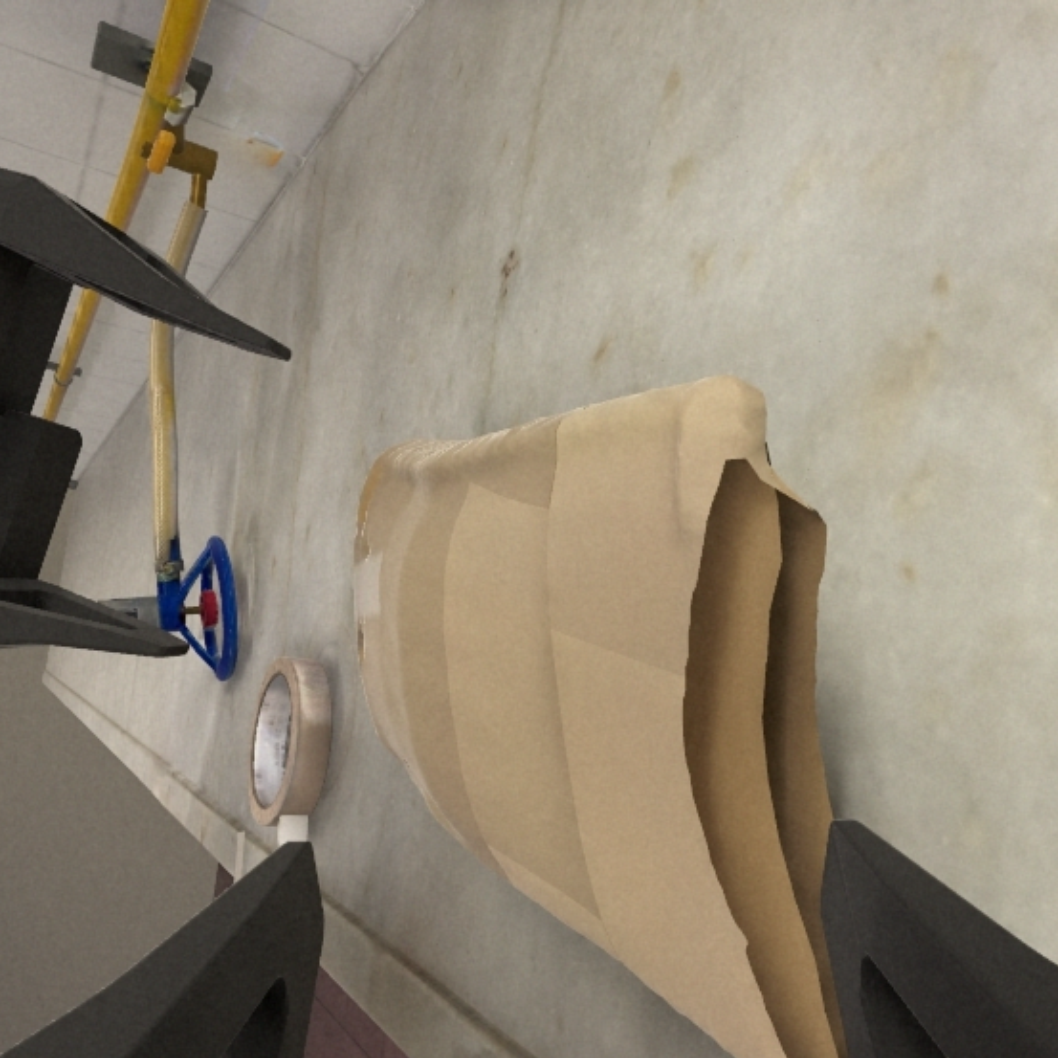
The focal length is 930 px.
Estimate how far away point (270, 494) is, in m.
0.716
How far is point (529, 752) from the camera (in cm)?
19.9
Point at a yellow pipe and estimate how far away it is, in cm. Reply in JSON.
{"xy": [175, 35], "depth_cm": 59.4}
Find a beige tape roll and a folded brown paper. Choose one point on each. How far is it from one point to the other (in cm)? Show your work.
Beige tape roll: at (293, 685), depth ≈ 52.2 cm
Folded brown paper: at (664, 592), depth ≈ 14.7 cm
Offset in the image plane ≈ 18.5 cm
Depth offset = 52.2 − 14.7 = 37.5 cm
Distance = √(offset in the image plane² + depth offset²) = √(18.5² + 37.5²) = 41.8 cm
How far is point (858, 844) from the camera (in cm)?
9.8
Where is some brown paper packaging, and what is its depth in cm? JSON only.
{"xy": [467, 647], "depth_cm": 20.9}
